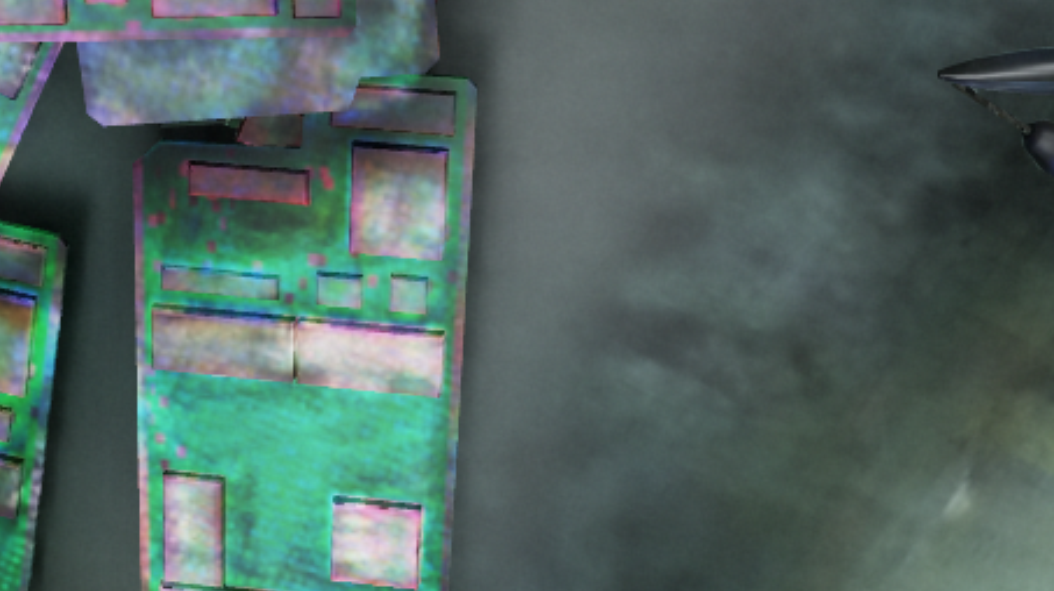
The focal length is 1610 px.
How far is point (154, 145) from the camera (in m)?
0.185
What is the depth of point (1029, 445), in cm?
18.8
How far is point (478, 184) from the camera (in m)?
0.187
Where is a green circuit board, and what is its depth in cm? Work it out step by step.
Position in the image: (287, 510)
Edge pixels: (137, 402), (457, 420)
Size in pixels = √((457 − 137)² + (420 − 402)²) = 321 px
Actual size ≈ 3.9 cm
Distance = focal length × actual size ÷ size in pixels = 1610 × 3.9 ÷ 321 = 19.6 cm
